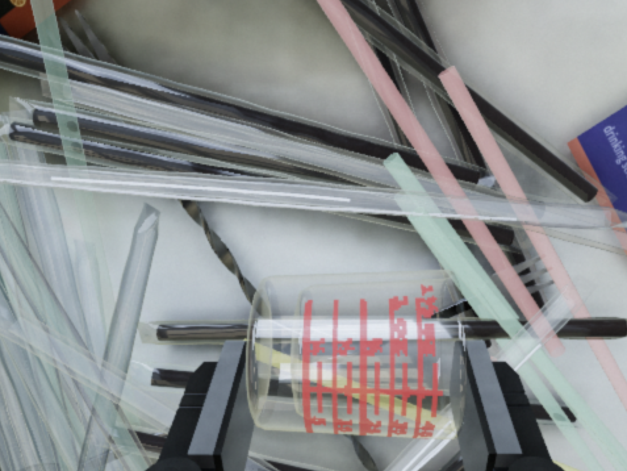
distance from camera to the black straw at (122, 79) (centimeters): 18.0
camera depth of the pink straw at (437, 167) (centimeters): 17.2
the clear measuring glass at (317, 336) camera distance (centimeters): 12.7
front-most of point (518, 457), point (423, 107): point (518, 457)
